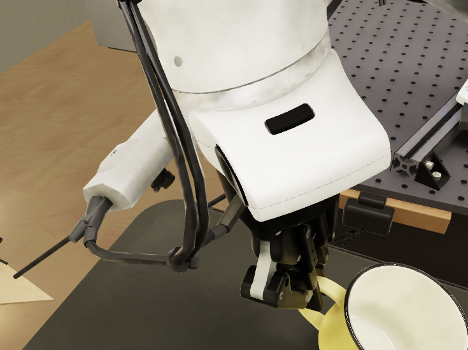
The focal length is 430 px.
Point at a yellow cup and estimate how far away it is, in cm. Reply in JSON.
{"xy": [370, 338], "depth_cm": 39.5}
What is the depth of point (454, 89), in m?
0.640
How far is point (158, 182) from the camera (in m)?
0.291
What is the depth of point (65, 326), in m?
0.490
